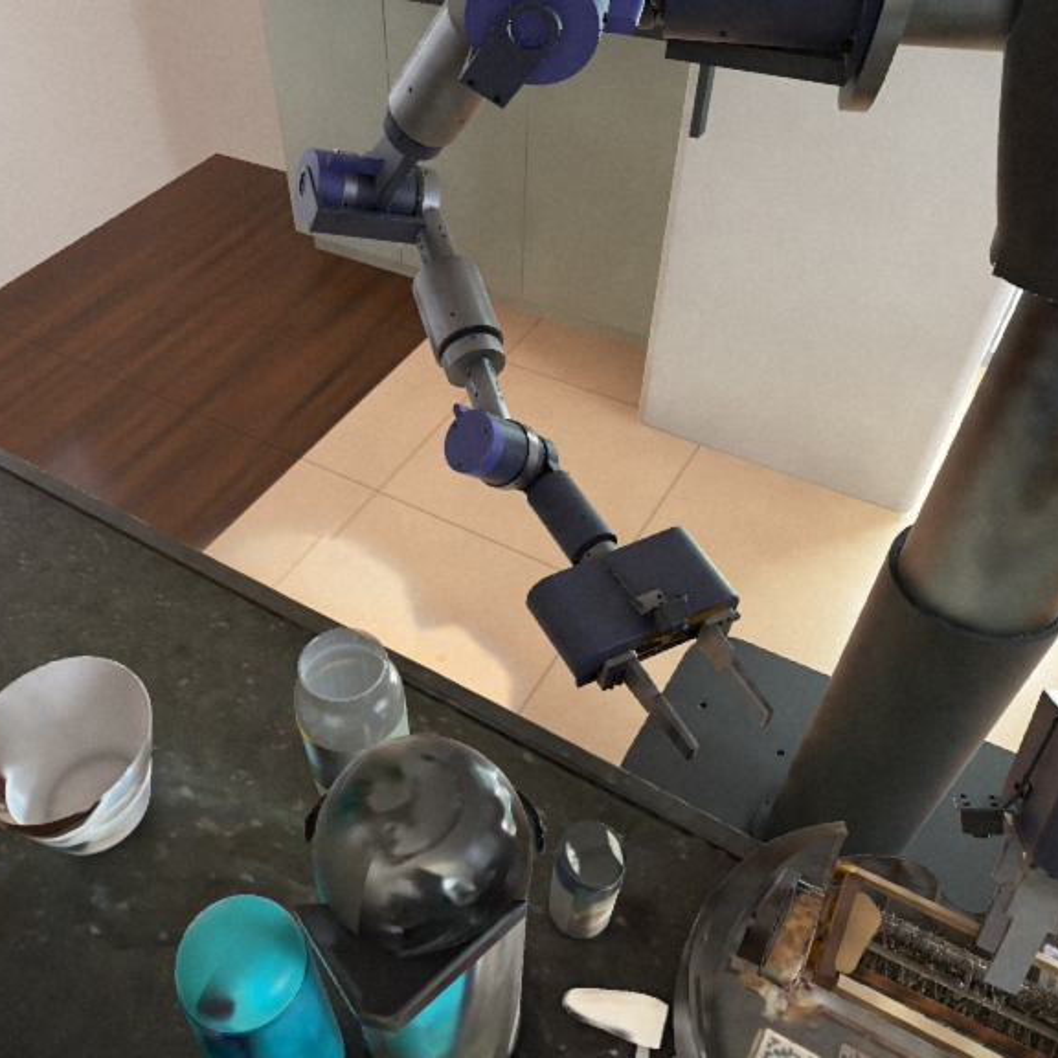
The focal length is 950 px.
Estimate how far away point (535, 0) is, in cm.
62.2
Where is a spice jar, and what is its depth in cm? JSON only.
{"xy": [581, 917], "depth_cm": 74.1}
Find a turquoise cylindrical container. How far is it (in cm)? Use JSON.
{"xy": [241, 967], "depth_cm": 58.0}
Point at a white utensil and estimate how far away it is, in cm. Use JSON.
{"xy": [643, 1024], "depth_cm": 70.1}
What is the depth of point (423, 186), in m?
1.025
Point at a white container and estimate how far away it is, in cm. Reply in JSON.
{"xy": [74, 713], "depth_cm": 89.4}
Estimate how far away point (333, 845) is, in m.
0.500
